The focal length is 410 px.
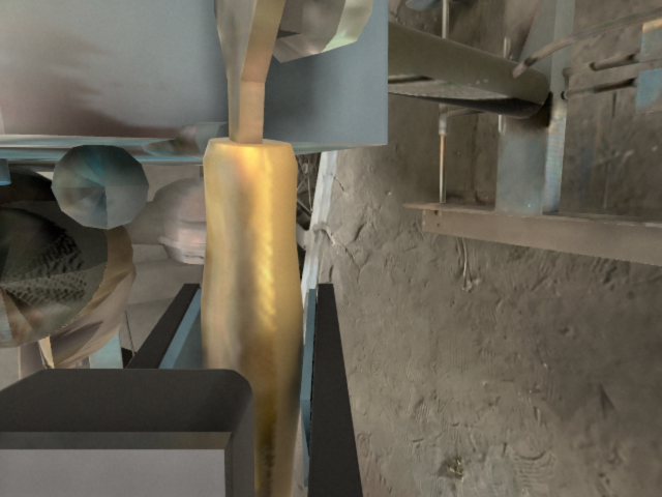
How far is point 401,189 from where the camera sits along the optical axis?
1.21m

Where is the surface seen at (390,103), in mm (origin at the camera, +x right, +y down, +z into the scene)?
(171, -417, 1184)

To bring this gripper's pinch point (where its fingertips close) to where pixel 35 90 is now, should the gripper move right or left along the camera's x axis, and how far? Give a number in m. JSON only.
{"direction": "left", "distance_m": 0.049}

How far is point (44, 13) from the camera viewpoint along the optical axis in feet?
0.31

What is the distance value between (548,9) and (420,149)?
0.52 meters

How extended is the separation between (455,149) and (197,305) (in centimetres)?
101.9

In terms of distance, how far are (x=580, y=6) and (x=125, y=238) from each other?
2.835ft

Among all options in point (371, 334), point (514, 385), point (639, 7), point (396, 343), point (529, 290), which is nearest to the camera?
point (639, 7)

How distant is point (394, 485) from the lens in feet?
4.61

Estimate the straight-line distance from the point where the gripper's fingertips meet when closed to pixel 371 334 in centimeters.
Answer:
135.0

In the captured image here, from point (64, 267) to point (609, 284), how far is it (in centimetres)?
84.1

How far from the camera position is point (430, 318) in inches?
46.07

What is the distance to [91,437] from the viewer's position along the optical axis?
0.086 feet

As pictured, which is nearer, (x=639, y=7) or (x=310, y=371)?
(x=310, y=371)

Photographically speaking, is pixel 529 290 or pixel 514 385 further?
pixel 514 385

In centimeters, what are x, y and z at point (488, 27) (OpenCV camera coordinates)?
(34.8, -48.7, 91.0)

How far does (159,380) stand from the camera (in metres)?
0.04

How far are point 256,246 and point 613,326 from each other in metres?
0.87

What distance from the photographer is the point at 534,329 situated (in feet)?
2.94

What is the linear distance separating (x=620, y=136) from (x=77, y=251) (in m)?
0.82

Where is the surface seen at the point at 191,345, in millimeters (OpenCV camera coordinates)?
(-33, 23, 99)

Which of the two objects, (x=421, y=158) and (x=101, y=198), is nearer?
(x=101, y=198)

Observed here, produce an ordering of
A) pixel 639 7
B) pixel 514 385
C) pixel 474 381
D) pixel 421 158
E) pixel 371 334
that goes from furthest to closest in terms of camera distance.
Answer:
pixel 371 334 > pixel 421 158 > pixel 474 381 > pixel 514 385 > pixel 639 7

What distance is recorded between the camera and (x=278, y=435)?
103 millimetres

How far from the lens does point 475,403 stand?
106.0cm

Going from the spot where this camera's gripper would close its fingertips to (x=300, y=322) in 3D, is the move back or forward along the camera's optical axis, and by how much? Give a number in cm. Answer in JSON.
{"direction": "back", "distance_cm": 2.1}

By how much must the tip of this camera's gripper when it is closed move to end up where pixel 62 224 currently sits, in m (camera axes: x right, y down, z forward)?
(-0.136, -0.037, 0.120)
